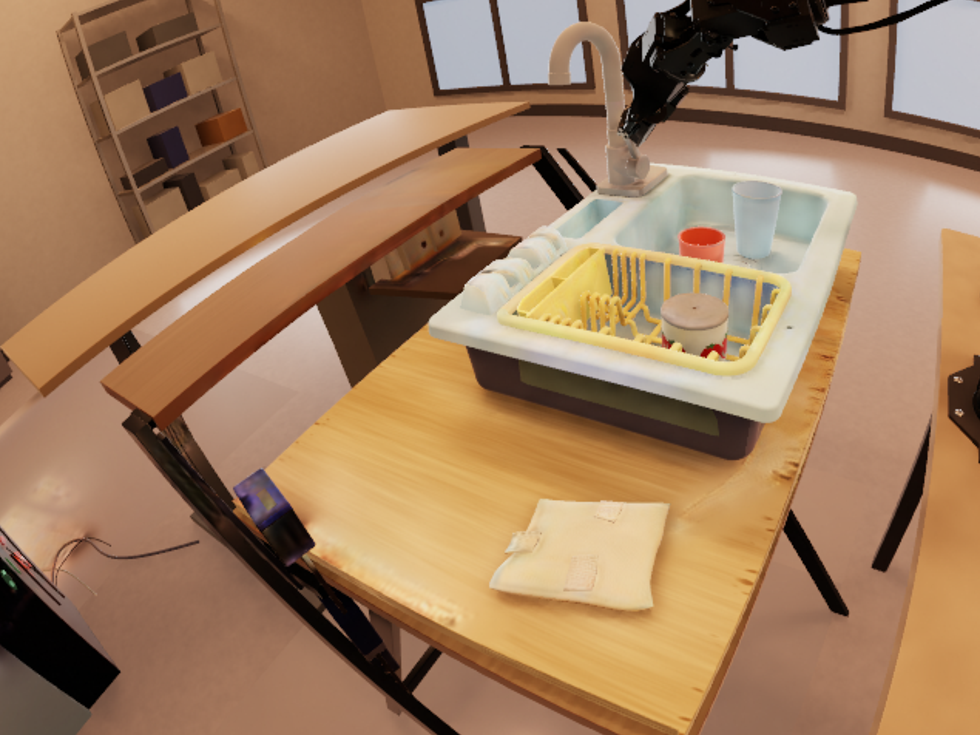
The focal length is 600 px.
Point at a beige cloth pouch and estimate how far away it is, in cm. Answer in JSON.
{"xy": [577, 561], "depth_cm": 35.0}
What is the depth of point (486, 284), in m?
0.43
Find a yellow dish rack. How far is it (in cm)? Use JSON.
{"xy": [587, 291], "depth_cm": 45.6}
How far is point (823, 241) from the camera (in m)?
0.47
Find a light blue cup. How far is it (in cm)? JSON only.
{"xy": [761, 201], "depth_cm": 52.1}
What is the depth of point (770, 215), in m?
0.53
